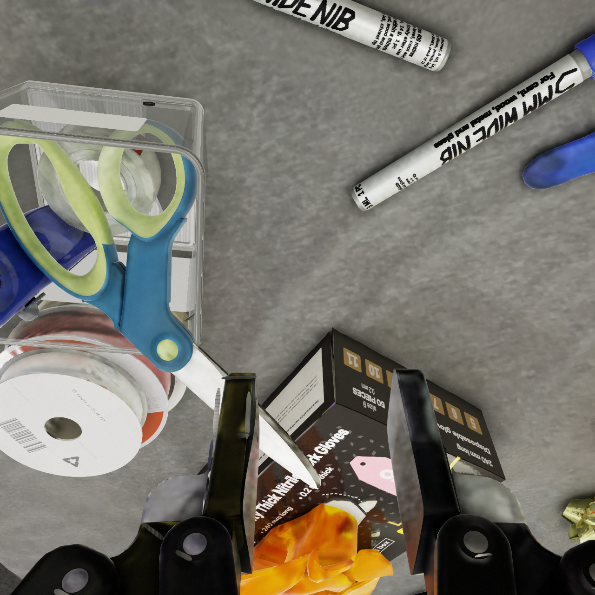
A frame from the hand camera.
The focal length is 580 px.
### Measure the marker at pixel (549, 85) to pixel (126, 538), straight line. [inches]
18in

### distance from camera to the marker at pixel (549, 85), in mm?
255mm

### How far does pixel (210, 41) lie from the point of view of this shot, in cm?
25cm

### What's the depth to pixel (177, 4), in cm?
25cm

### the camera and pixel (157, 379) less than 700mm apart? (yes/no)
Yes

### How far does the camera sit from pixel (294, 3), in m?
0.23m

